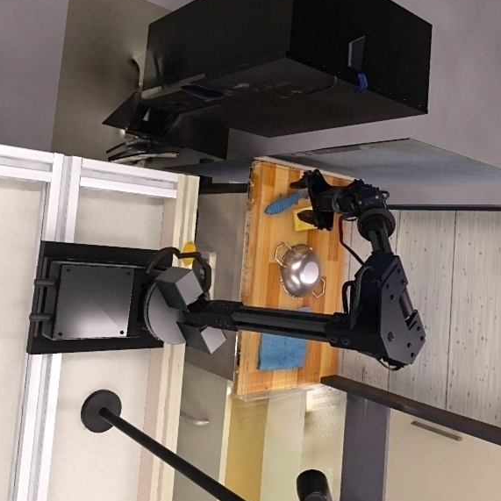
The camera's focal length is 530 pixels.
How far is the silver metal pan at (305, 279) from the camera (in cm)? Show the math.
True span ≈ 8.9 cm
Edges: (293, 245), (306, 294)
Apparent span = √((306 − 293)² + (294 − 245)²) = 51 px
Depth = focal length × true span ÷ apparent span = 530 × 8.9 ÷ 51 = 92.5 cm
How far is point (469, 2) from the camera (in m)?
2.389
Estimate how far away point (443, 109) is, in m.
2.236
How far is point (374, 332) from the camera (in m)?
0.473
